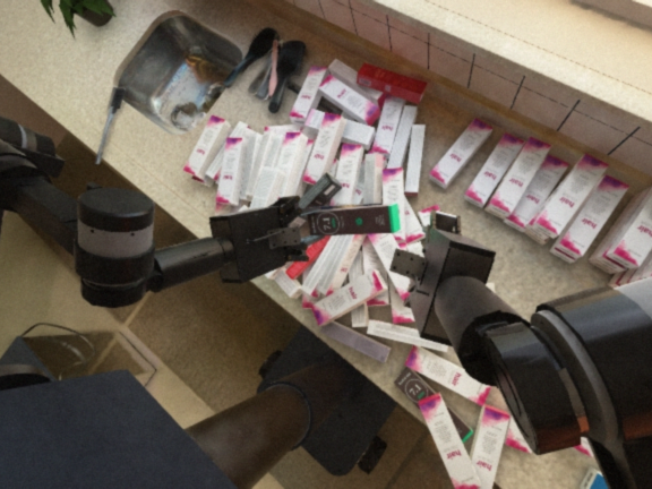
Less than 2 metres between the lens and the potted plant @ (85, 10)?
Yes

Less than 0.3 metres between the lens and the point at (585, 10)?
No

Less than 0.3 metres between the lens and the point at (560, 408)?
Yes

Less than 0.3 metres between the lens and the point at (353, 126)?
No

